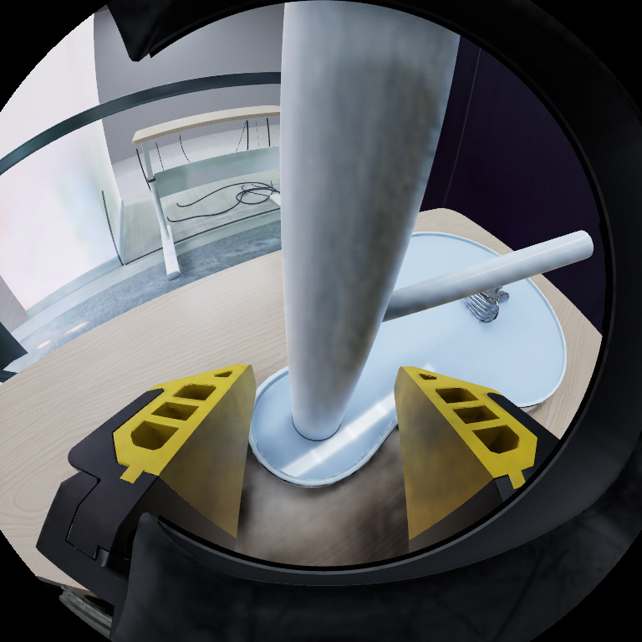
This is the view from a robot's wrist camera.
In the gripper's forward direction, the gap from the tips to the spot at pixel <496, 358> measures 1.2 inches.
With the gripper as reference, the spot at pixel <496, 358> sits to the right.
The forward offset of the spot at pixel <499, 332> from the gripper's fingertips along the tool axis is 2.0 inches.
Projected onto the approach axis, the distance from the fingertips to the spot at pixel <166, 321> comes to 2.1 inches.
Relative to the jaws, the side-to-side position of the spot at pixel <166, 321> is 4.0 inches to the left.
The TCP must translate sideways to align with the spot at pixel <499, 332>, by 4.6 inches to the right.
